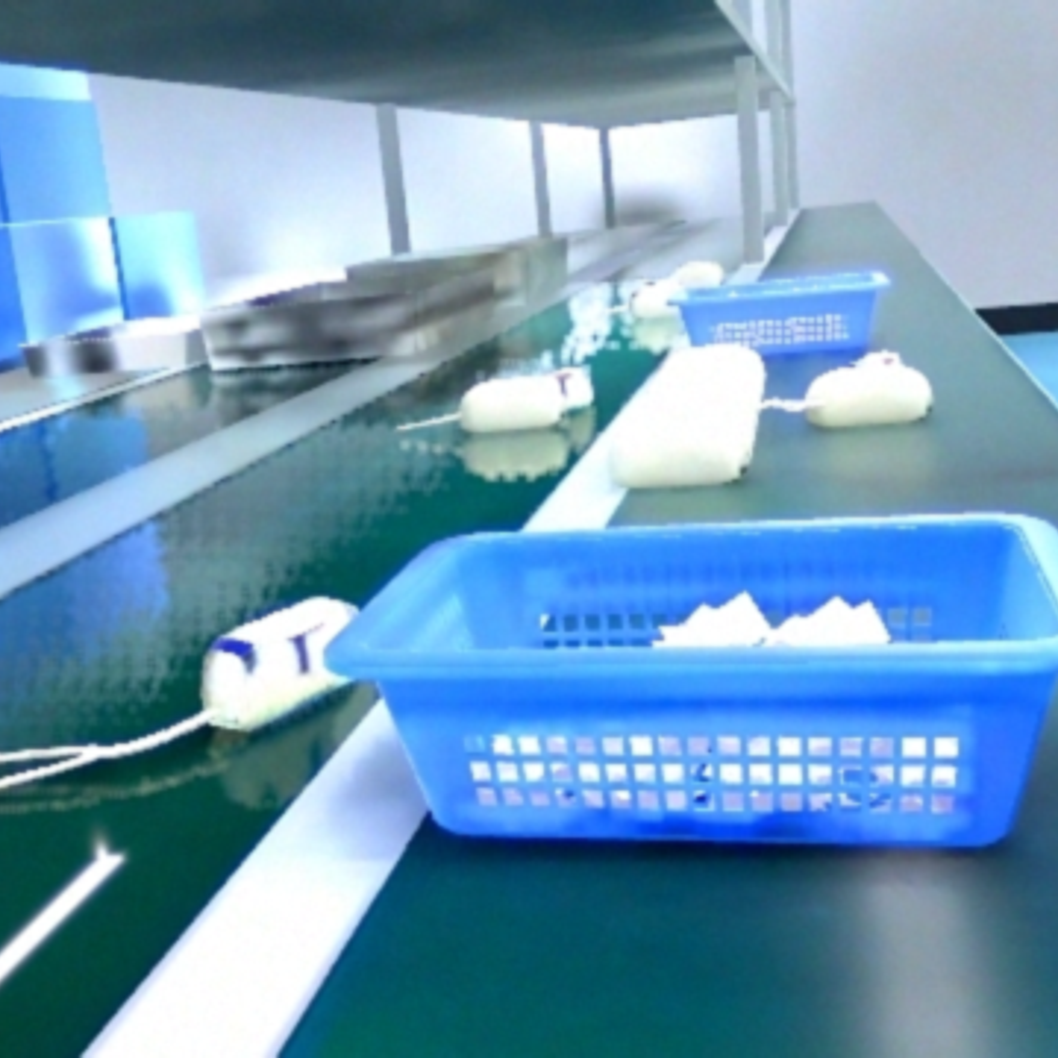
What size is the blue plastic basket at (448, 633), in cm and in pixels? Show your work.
True size ≈ 19.7 cm
Edge pixels: (376, 680), (1055, 680)
Size in pixels = 1055 − 376 = 679 px
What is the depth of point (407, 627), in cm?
49.5
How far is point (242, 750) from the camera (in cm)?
57.1
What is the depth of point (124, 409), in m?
1.72
